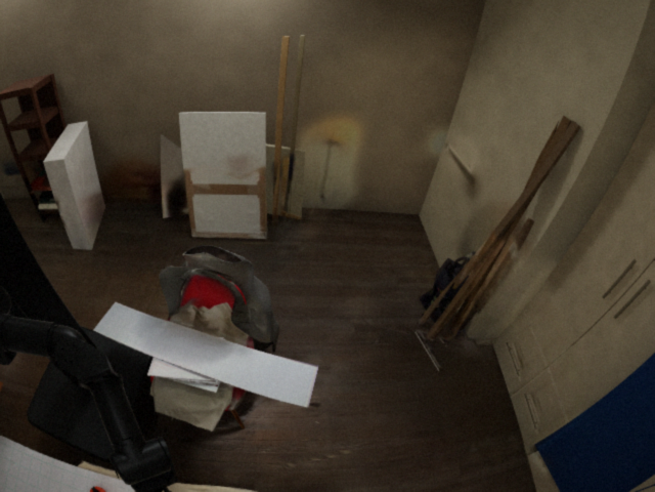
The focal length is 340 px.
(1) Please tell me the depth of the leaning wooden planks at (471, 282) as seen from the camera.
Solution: 1.75 metres.
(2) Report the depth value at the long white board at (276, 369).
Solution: 1.30 metres.
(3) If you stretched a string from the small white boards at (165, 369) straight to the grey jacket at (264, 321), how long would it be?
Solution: 0.46 metres.
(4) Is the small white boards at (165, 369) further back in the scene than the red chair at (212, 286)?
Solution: No.
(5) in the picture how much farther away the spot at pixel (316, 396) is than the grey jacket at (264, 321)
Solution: 0.37 metres.
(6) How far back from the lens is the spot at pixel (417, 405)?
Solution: 1.75 metres.
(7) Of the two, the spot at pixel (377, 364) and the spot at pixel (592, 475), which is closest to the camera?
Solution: The spot at pixel (592, 475).
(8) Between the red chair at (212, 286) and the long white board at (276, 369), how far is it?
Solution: 0.44 metres.
